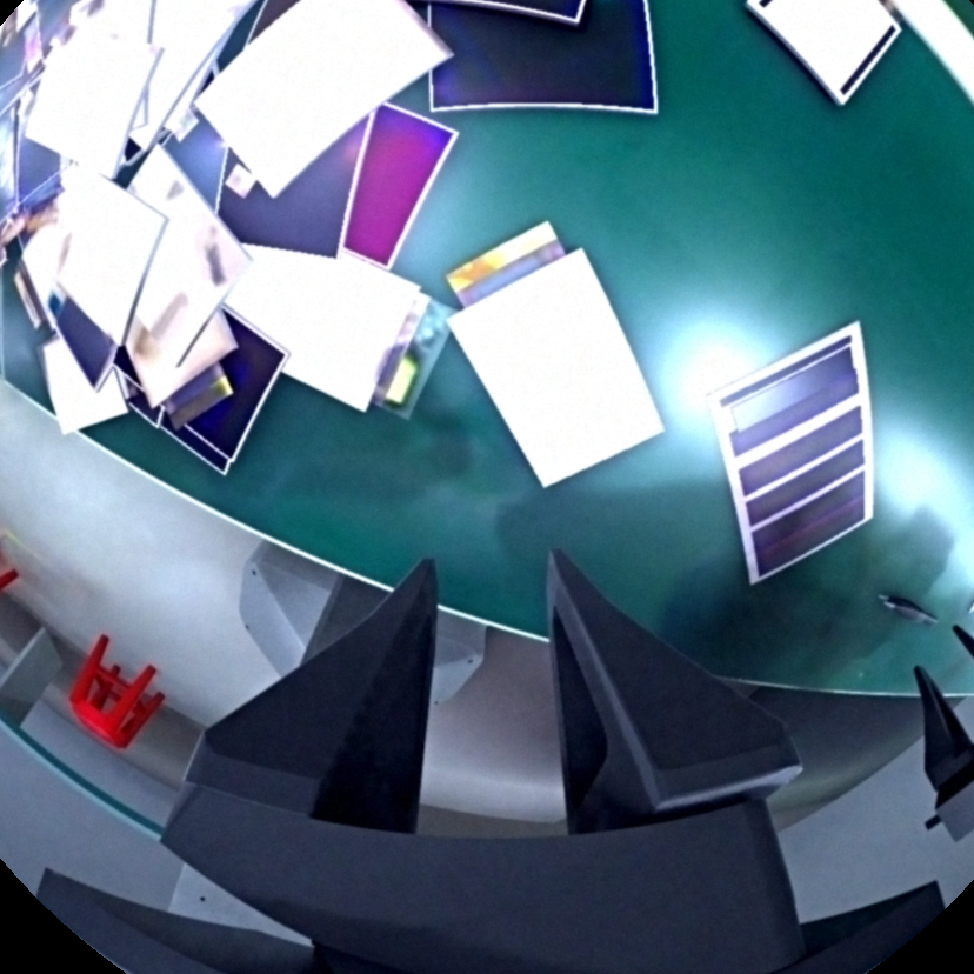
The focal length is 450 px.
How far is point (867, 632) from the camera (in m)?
0.19
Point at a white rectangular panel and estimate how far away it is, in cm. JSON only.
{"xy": [105, 138], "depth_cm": 7.8}
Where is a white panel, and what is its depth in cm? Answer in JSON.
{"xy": [513, 341], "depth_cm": 12.8}
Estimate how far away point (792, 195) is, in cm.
10.5
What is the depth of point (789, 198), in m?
0.11
